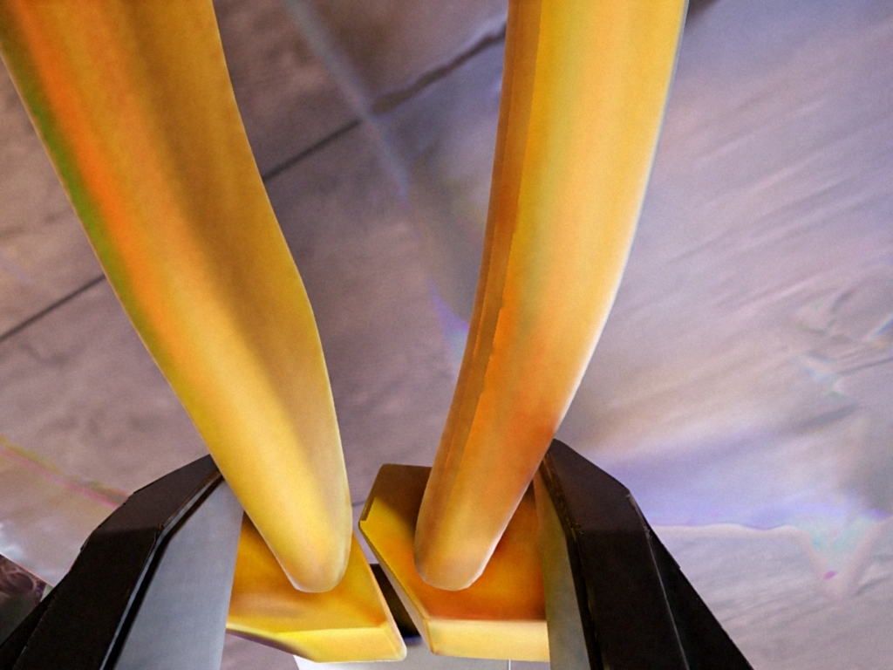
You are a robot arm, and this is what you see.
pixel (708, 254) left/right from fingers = right by 57mm
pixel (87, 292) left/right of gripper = left
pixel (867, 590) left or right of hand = right
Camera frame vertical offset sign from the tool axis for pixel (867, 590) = down
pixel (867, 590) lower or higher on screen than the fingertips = lower
